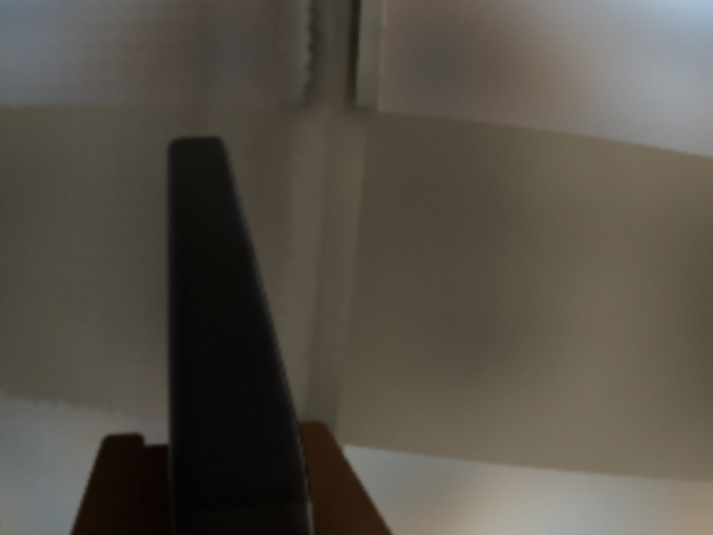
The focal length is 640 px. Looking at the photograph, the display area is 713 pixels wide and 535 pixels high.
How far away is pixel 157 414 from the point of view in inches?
8.10

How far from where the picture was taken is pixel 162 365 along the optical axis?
20.7 centimetres

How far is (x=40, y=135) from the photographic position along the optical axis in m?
0.114

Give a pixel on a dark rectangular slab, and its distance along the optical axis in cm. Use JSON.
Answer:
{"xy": [213, 401], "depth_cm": 4.1}

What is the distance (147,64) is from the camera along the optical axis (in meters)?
0.169

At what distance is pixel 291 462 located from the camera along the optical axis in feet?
0.124

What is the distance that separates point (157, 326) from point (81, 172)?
7.6 cm

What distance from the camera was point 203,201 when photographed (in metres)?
0.069

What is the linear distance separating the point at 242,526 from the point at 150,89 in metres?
0.161

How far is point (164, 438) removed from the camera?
0.709 ft

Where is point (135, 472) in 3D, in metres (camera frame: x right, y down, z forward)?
(-0.020, 0.019, 0.055)

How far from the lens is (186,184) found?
0.073m

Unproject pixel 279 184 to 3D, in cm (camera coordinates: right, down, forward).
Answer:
(-5.0, -5.5, 42.2)
